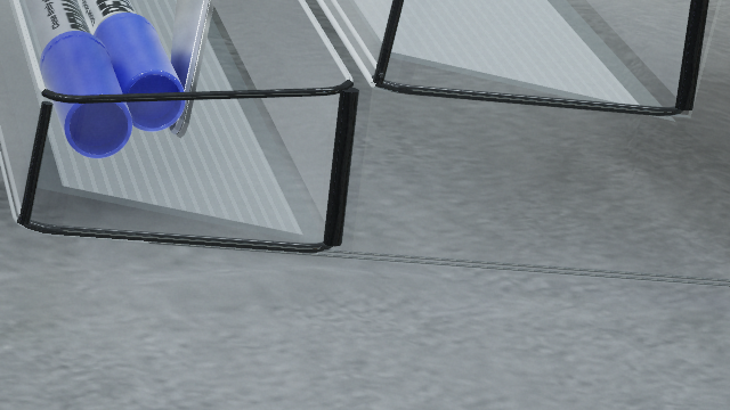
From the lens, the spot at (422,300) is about 62 centimetres away.
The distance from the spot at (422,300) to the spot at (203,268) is 5 centimetres.
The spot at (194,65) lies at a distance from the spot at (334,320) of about 11 centimetres.
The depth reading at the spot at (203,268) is 62 centimetres.
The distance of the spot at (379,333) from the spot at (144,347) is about 6 centimetres.
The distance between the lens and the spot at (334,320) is 60 centimetres.
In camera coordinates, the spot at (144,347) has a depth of 57 centimetres.
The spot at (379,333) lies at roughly 60 centimetres from the camera.
